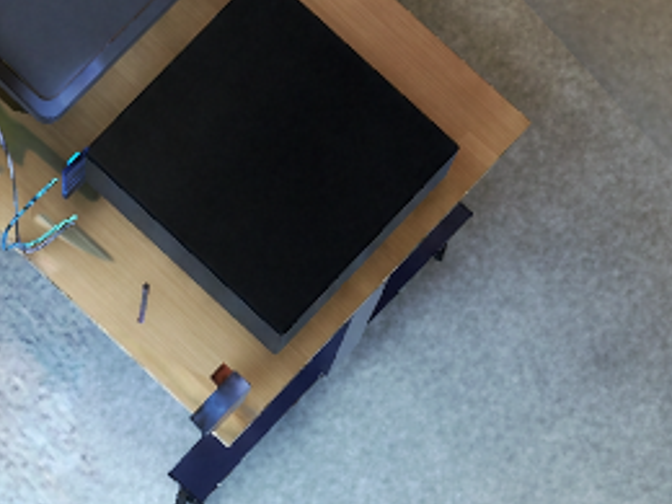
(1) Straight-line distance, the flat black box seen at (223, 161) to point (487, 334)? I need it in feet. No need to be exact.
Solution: Around 3 feet.
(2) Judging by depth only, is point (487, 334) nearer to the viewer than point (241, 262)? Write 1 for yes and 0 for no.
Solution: 0
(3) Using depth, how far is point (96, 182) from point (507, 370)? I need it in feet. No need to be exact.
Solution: ~3 feet
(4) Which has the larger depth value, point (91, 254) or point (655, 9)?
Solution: Point (655, 9) is further away.
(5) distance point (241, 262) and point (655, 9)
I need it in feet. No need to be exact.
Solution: Straight line: 4 feet.
